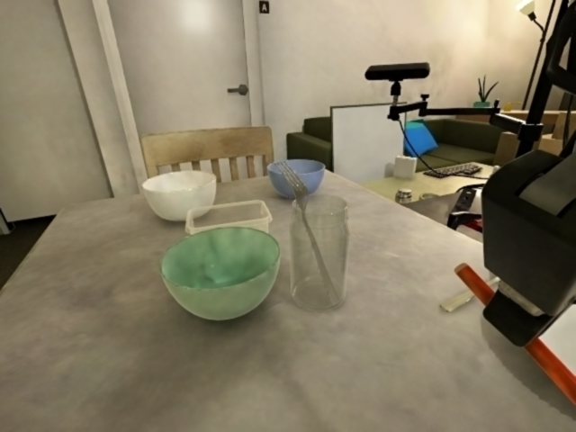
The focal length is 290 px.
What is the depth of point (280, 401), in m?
0.274
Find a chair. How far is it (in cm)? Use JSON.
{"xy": [225, 144], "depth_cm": 98.3}
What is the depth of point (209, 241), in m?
0.437
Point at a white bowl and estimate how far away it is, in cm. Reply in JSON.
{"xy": [175, 197], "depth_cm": 58.5}
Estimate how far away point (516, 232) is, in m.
0.082
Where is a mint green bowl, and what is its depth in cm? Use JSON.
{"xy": [237, 270], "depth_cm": 44.1}
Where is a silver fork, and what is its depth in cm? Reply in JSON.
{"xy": [302, 193], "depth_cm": 36.8}
